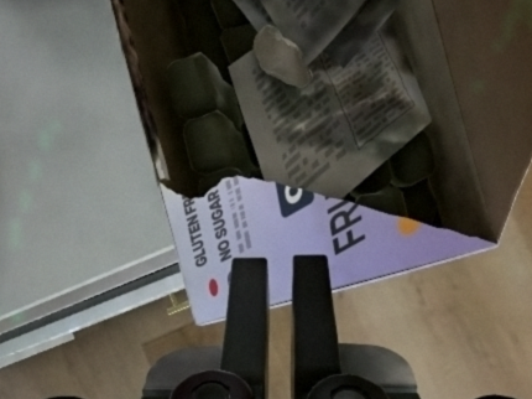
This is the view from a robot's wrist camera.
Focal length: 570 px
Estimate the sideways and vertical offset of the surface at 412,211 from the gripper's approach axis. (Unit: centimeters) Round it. Right by 8 centimeters and down by 8 centimeters
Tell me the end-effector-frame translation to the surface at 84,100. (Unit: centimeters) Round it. Left by 14 centimeters, down by 4 centimeters and forward by 30 centimeters
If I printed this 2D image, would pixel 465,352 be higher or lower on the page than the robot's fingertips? Lower
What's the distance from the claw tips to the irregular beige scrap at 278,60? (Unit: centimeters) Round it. ~18 centimeters
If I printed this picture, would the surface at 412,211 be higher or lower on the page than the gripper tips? Higher
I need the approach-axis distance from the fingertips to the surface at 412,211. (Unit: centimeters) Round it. ~21 centimeters
